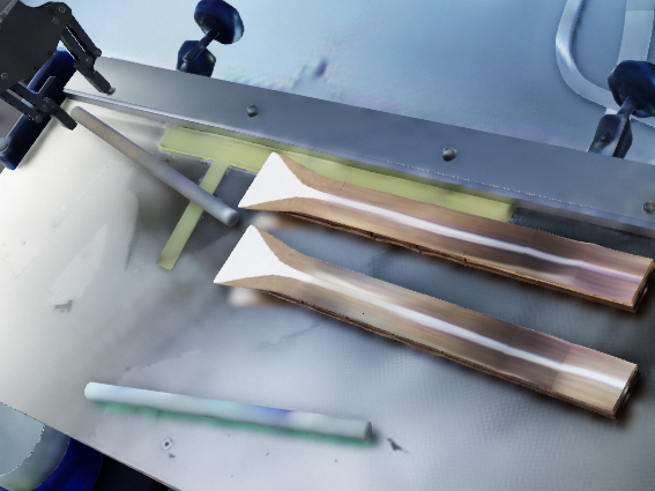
Along the camera's viewing axis, the long thin rod at pixel (114, 141) is 102 cm out.
Checking point (454, 133) against point (601, 419), the farther from the camera turns out to be point (454, 133).
Looking at point (68, 205) and the long brown strip at pixel (481, 251), the camera sits closer to the long brown strip at pixel (481, 251).
